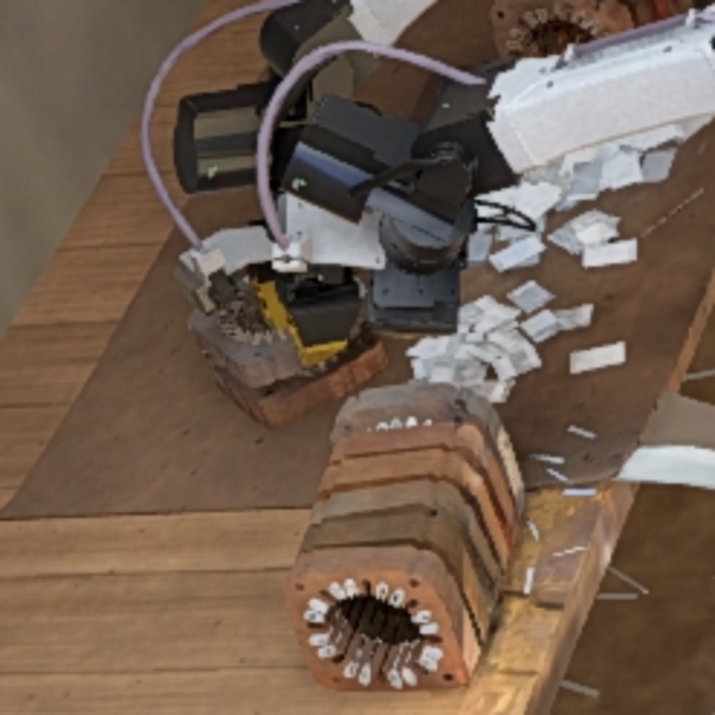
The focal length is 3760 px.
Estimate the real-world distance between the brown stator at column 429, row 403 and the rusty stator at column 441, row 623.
0.18 meters

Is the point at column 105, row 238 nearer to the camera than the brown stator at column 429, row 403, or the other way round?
the brown stator at column 429, row 403

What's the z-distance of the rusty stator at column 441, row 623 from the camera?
2.59 meters

